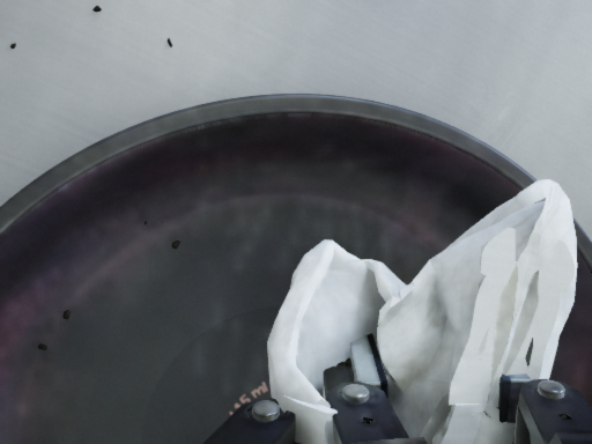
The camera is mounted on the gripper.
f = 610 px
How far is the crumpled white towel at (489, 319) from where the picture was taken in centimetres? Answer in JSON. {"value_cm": 12.8}
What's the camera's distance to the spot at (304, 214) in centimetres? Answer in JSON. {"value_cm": 27.6}
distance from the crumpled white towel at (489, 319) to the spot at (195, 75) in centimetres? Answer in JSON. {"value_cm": 18.0}
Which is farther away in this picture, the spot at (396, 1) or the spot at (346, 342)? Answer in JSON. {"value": "spot at (396, 1)"}
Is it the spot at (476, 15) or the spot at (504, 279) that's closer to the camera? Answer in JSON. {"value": "spot at (504, 279)"}
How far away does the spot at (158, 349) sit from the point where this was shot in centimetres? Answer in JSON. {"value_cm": 27.0}
